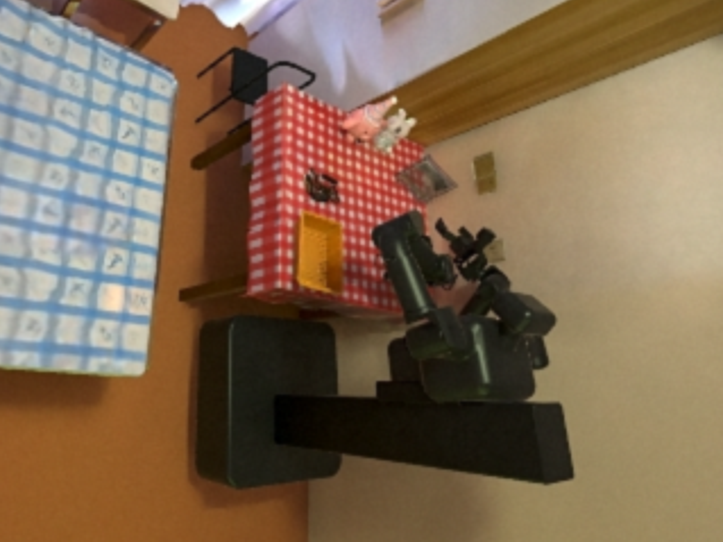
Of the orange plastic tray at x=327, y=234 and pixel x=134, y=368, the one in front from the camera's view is pixel x=134, y=368.
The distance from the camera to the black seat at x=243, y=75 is 2.28 m.
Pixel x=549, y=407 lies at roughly 1.54 m from the camera.
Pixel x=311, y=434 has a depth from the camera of 1.98 m.
